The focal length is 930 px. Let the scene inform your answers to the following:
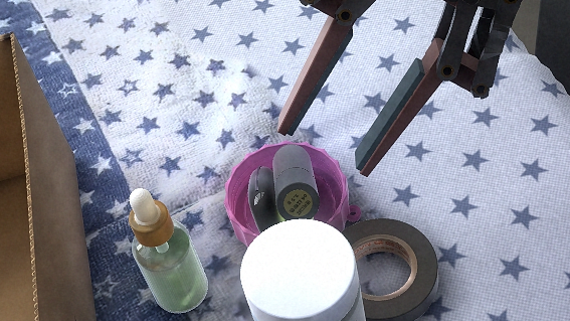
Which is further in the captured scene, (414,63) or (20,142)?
(20,142)

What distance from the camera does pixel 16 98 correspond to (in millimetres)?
526

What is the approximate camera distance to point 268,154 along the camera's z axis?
53.8 centimetres

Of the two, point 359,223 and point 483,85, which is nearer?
point 483,85

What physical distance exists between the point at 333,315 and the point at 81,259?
0.18 metres

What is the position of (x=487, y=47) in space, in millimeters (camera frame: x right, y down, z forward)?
(92, -51, 420)

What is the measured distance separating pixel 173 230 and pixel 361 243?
4.06 inches

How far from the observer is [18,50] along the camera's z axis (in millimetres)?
495

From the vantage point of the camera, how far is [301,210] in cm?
46.7

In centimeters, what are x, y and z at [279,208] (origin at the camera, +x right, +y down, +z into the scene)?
(-0.3, 2.4, 46.6)

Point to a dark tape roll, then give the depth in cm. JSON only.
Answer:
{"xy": [385, 311], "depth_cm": 46.9}

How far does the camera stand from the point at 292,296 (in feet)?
1.25

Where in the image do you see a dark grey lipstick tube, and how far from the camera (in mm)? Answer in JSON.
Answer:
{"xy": [294, 186], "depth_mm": 463}

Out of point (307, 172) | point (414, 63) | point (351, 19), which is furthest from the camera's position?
point (307, 172)

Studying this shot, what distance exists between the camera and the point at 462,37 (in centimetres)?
41.6

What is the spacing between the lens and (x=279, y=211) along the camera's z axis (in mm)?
467

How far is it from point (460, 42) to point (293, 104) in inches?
3.29

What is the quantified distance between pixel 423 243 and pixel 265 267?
12.7 centimetres

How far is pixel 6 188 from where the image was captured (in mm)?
567

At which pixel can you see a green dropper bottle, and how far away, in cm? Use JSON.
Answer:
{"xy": [174, 260], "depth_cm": 46.1}
